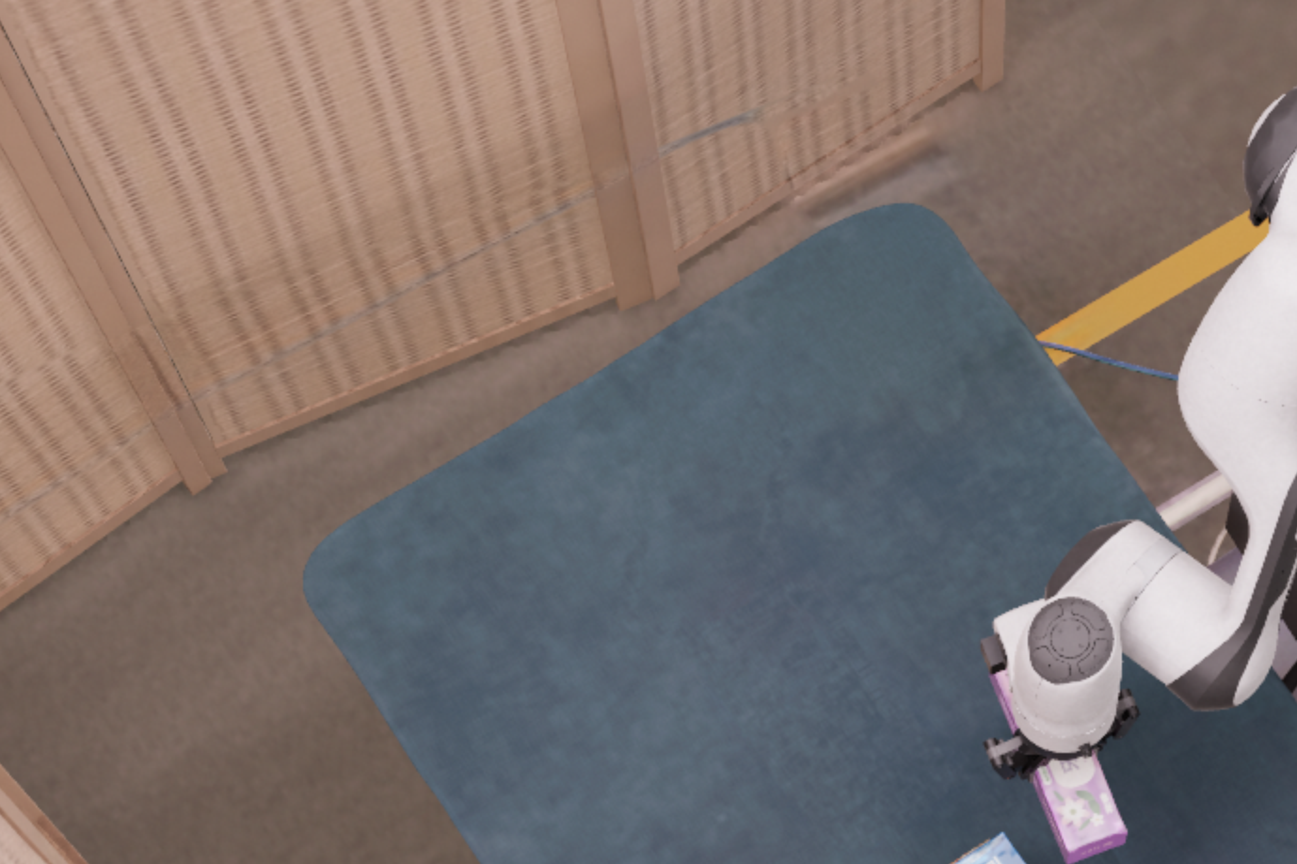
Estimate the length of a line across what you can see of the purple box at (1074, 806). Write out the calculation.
Physical span ≈ 6.0 cm
Edges: (1047, 818), (1110, 792)
Apparent span = √((1110 - 1047)² + (818 - 792)²) = 68 px
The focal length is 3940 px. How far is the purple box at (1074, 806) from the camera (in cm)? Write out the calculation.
Depth = focal length × physical span / apparent span = 3940 × 6.0 / 68 = 347.6 cm
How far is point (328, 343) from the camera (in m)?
4.340
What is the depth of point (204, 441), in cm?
443.5
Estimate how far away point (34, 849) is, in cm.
344.9
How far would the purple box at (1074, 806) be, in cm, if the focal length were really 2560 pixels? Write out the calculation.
Depth = focal length × physical span / apparent span = 2560 × 6.0 / 68 = 225.9 cm
